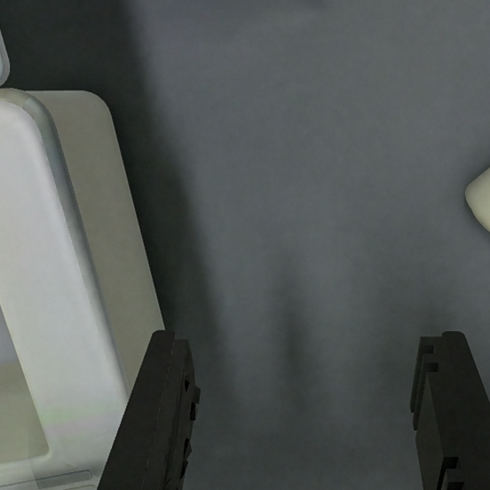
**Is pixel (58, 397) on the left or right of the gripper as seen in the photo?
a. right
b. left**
b.

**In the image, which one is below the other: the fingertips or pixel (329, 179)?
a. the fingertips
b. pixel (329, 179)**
a.

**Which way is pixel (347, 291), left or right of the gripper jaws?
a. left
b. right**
b.

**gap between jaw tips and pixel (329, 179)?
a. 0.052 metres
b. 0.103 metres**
b.

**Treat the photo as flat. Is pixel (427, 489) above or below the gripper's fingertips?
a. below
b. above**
a.

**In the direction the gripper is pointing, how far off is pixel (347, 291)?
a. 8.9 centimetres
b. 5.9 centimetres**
a.

